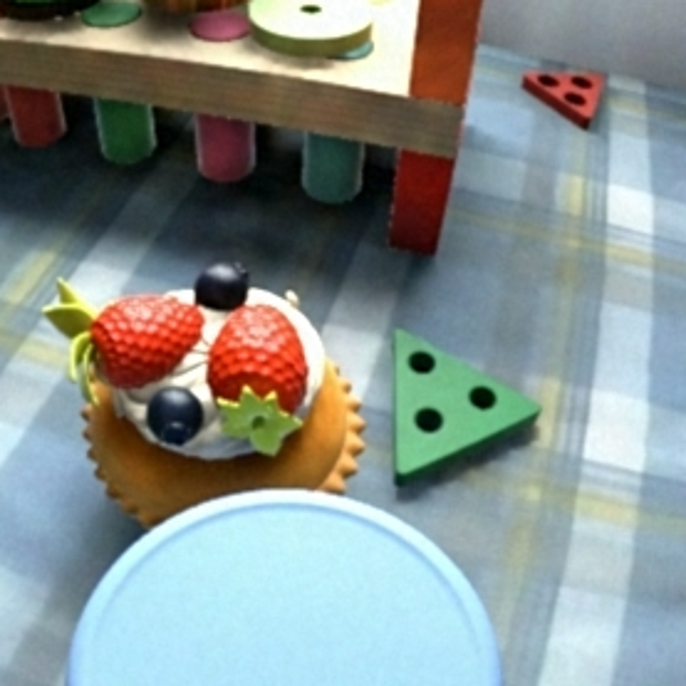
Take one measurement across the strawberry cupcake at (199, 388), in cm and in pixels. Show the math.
Physical span ~ 6.5 cm
Opposite edges: (82, 409), (336, 364)
Apparent span = sqrt((336 - 82)**2 + (409 - 364)**2) = 258 px
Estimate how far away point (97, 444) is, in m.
0.180
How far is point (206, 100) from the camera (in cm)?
25.8
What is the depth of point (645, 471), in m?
0.217
